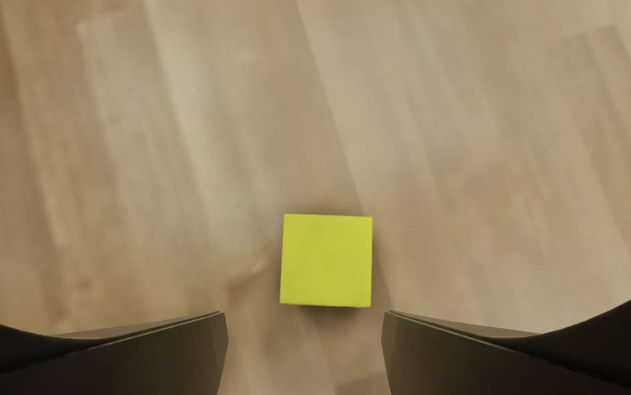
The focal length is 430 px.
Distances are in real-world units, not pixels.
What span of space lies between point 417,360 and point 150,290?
0.324ft

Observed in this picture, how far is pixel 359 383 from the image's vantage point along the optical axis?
138 millimetres

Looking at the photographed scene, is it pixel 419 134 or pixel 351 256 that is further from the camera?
pixel 419 134

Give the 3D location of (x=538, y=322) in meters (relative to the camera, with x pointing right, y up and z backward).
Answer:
(0.074, -0.041, -0.141)

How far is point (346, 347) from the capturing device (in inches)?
5.53

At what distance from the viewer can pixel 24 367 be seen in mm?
39

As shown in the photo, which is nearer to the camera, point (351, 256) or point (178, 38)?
point (351, 256)

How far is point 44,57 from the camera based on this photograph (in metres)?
0.160

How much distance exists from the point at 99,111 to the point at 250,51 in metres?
0.060

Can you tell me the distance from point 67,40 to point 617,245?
21.0 centimetres

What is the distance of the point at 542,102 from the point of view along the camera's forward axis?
6.04 inches

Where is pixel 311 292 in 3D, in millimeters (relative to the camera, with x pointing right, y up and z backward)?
(-1, -27, -118)

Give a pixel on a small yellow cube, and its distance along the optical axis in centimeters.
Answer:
(319,277), 11.9 centimeters

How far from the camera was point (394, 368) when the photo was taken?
4.00 inches

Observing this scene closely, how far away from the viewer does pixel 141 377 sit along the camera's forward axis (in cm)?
6.3

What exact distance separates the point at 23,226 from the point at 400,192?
13.3 centimetres

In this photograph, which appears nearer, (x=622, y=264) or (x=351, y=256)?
(x=351, y=256)

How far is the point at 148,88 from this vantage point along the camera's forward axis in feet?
0.515
